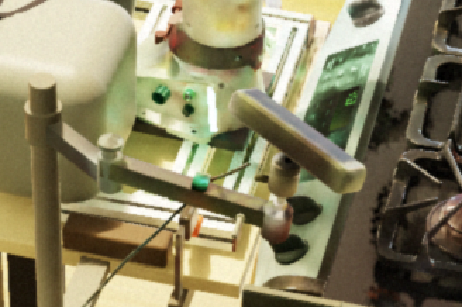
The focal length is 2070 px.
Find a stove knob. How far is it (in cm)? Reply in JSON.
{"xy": [283, 257], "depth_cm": 265.1}
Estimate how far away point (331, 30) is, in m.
3.090
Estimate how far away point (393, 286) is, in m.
2.600
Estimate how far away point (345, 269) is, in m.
2.618
